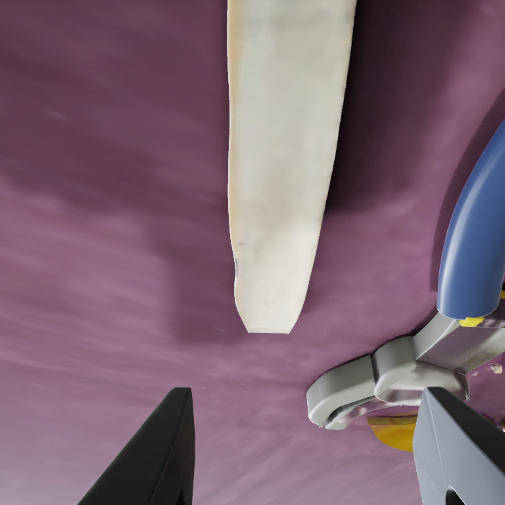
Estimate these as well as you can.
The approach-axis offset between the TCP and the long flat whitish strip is six centimetres.
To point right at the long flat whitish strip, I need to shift zero centimetres left and three centimetres up.
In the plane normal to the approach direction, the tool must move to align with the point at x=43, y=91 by six centimetres left and four centimetres up.
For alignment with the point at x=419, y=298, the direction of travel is right.
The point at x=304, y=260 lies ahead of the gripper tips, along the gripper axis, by eight centimetres.
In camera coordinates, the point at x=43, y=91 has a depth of twelve centimetres.
